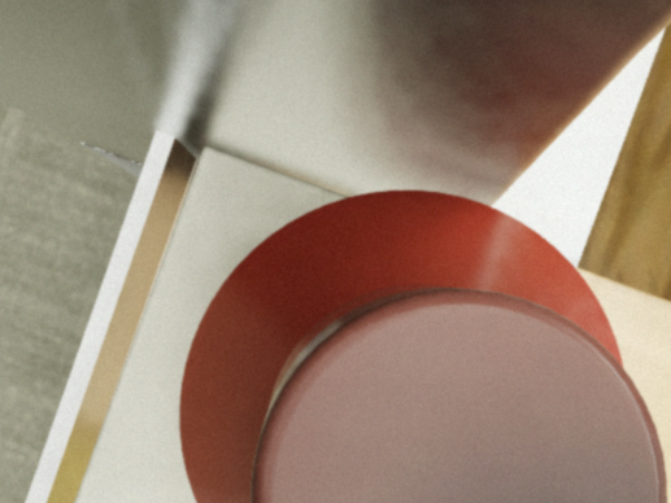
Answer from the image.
Input: Which has more distance from the camera: the point at <44, 468> or the point at <321, 445>?
Options: the point at <44, 468> | the point at <321, 445>
Output: the point at <44, 468>
Input: the depth at the point at <621, 96>?
Options: 305 mm | 1386 mm | 650 mm | 2955 mm
Output: 305 mm
Input: depth of the point at <636, 30>
Options: 47 mm | 77 mm
Output: 47 mm
Input: At what distance from the camera does the point at <271, 437> appear?
Options: 63 mm | 21 mm | 37 mm | 109 mm
Output: 63 mm
Input: Find the distance between the point at <644, 437> and the point at <44, 468>.
Options: 243 mm | 130 mm
Output: 130 mm
